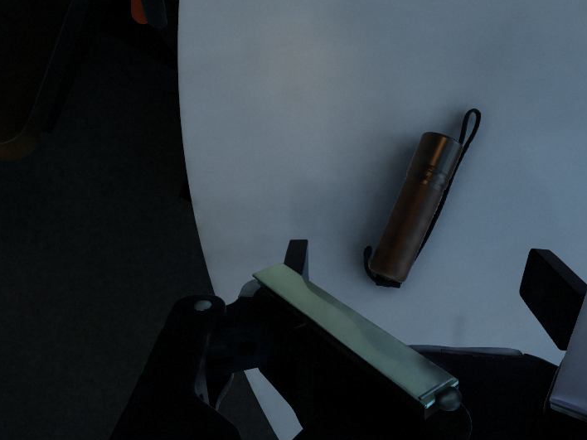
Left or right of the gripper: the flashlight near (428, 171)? right
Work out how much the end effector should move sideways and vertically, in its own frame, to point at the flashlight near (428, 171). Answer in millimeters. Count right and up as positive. 20, 14
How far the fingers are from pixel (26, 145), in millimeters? 250
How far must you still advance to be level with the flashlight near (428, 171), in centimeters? 8.1
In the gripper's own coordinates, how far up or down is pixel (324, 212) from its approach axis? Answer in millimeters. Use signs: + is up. -16
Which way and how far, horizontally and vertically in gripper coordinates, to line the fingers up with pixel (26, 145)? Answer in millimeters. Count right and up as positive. -228, 26
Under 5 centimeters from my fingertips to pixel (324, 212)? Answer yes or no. no
